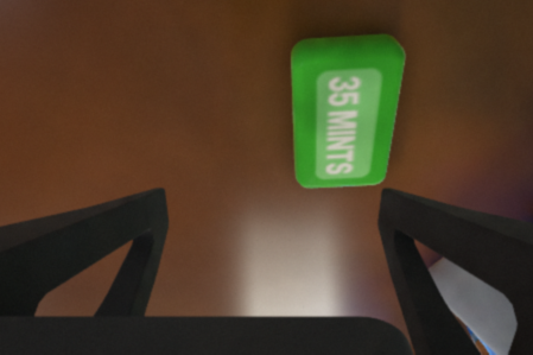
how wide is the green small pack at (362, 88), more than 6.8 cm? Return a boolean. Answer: false
